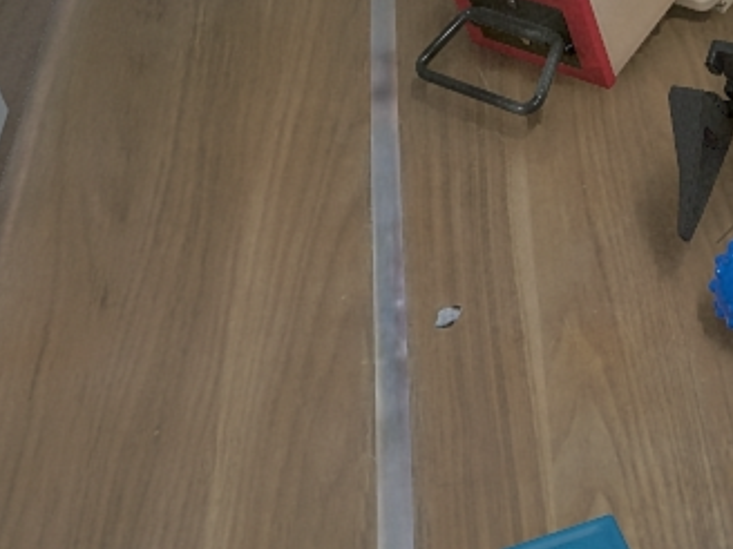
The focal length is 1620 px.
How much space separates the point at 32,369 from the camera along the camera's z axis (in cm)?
94.0

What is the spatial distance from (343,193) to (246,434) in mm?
200

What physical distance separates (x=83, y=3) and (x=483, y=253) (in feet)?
1.483

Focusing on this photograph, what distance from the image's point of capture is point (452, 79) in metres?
1.030

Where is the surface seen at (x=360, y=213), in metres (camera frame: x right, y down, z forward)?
(-0.003, -0.037, 0.990)

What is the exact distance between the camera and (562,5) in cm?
99.2

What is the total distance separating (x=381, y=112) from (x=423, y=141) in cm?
4.7

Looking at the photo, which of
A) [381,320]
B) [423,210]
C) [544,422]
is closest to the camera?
[544,422]

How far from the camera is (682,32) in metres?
1.067

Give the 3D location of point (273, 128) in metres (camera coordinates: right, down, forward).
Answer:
(-0.061, -0.096, 1.072)

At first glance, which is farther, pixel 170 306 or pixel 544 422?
pixel 170 306

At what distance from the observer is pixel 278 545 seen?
2.652 ft

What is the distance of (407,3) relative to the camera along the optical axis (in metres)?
1.155

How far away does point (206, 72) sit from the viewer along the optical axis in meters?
1.136

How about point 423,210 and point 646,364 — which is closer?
point 646,364

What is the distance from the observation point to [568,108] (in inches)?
40.52

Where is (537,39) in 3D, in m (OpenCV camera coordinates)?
(0.108, -0.148, 1.018)

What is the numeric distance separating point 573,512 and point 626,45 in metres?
0.369

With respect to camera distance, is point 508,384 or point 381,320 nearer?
point 508,384

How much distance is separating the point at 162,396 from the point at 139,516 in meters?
0.086

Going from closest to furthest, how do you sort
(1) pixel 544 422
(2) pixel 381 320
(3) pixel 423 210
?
(1) pixel 544 422 < (2) pixel 381 320 < (3) pixel 423 210

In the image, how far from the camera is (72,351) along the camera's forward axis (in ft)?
3.101

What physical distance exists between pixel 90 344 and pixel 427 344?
0.201 m
